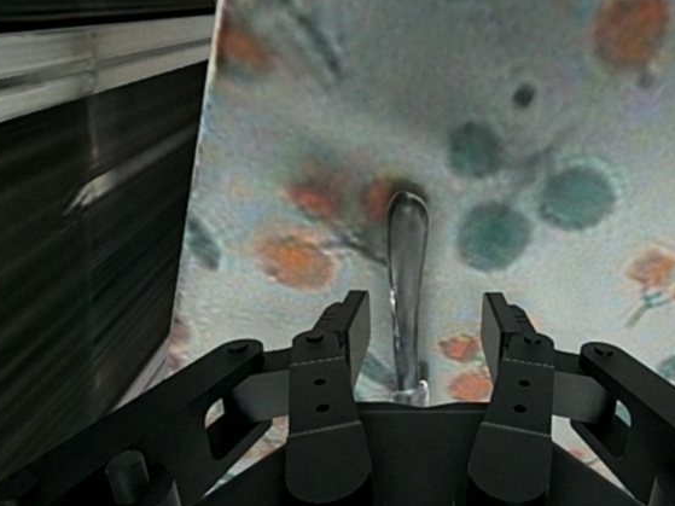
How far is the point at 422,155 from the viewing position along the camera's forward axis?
0.153 meters

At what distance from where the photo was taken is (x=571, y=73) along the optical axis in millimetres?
127

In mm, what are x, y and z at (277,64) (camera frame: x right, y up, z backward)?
(-15, 61, -149)

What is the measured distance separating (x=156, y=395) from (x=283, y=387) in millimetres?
28

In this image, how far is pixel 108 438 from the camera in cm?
8.6

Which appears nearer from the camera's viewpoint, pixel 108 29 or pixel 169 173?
pixel 108 29

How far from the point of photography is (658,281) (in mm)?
158

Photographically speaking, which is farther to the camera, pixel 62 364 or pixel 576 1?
pixel 62 364

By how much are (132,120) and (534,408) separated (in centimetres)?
63.5

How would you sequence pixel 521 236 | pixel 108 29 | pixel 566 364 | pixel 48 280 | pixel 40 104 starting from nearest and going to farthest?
pixel 566 364 → pixel 521 236 → pixel 40 104 → pixel 108 29 → pixel 48 280

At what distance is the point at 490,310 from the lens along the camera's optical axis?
0.128m

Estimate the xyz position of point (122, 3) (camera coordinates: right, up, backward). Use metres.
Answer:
(-0.210, 0.265, -0.542)

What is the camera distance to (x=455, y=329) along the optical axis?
19.4 centimetres

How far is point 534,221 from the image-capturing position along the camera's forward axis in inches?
6.18

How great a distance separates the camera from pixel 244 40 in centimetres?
14.8

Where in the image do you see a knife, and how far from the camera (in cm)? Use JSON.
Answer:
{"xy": [403, 324], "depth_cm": 18.0}

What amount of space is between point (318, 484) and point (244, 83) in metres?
0.134

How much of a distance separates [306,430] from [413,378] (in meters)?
0.135
